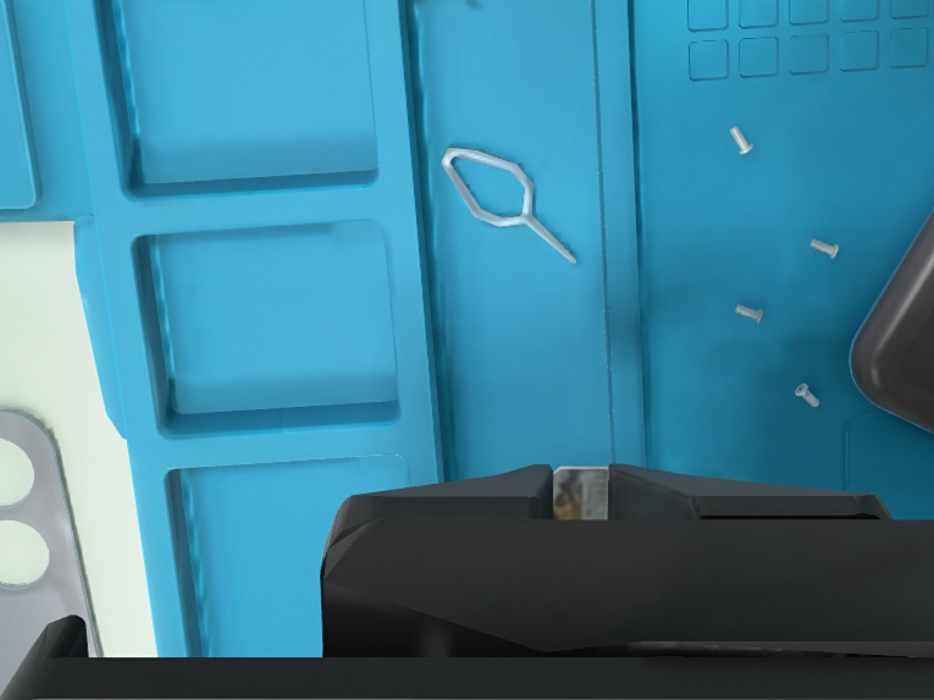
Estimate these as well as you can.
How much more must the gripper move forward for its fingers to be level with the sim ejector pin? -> 3.3 cm
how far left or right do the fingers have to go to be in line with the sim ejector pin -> left: 0.9 cm
